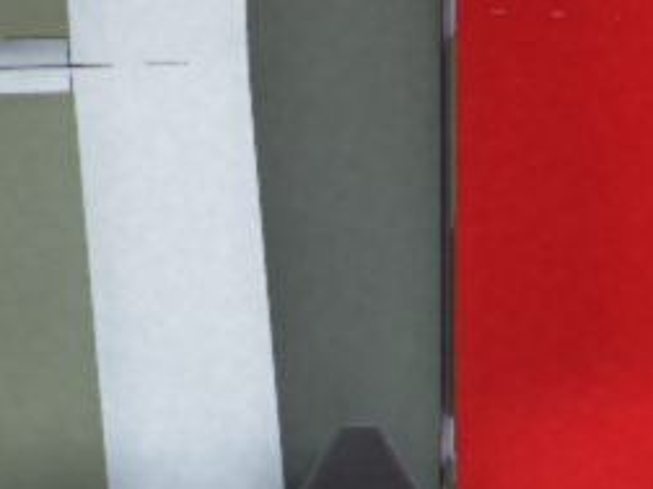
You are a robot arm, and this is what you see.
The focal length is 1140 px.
### How far away does the spot at pixel (x=1, y=34) sit from the point where this was shot? Measure in centimeters. Answer in a sentence.
Its depth is about 10.1cm.

### Estimate the camera's range to the spot at pixel (x=296, y=58). Measure in centimeters. Tell me briefly.
Depth: 11.5cm.

### Along the viewing direction, how far away is the spot at pixel (x=161, y=97)? Measure in centimeters. Tell me briefly.
Approximately 10.7cm.

### Can you tell me which is farther away, the spot at pixel (x=548, y=423) or the spot at pixel (x=19, y=244)? Answer in a sentence.
The more distant is the spot at pixel (x=548, y=423).

